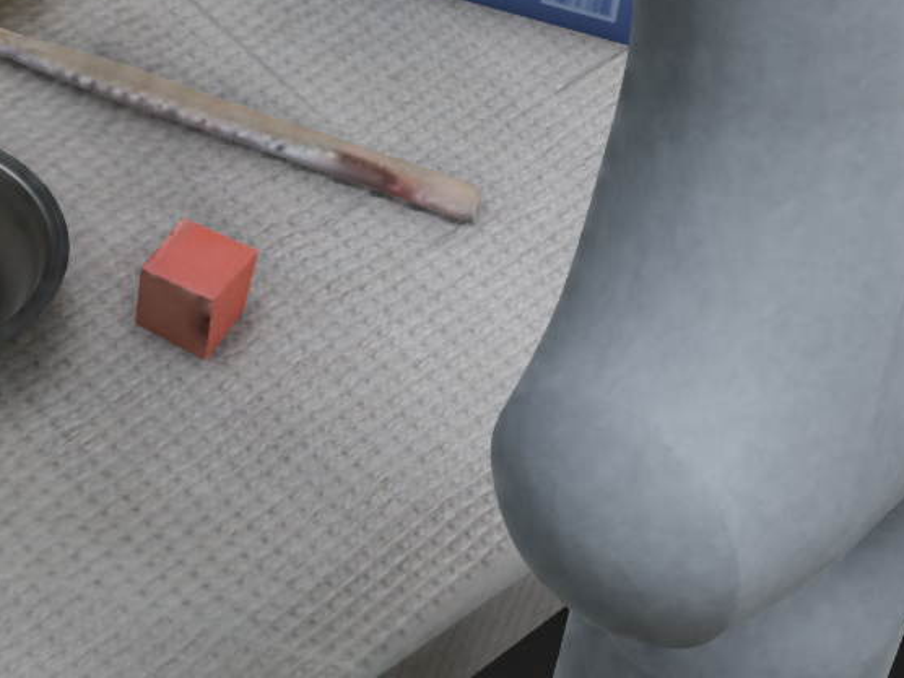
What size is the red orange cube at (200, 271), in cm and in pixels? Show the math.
Actual size ≈ 5.0 cm
Edges: (167, 339), (219, 234)
Size in the image = sqrt((219 - 167)^2 + (339 - 234)^2) = 117 px
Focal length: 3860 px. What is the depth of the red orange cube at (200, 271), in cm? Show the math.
Distance from the camera = focal length * actual size / size in the image = 3860 * 5.0 / 117 = 165.0 cm
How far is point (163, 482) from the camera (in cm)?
158.0
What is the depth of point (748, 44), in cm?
108.2
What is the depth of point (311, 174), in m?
1.715
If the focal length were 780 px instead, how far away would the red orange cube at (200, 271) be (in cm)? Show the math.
Distance from the camera = focal length * actual size / size in the image = 780 * 5.0 / 117 = 33.3 cm
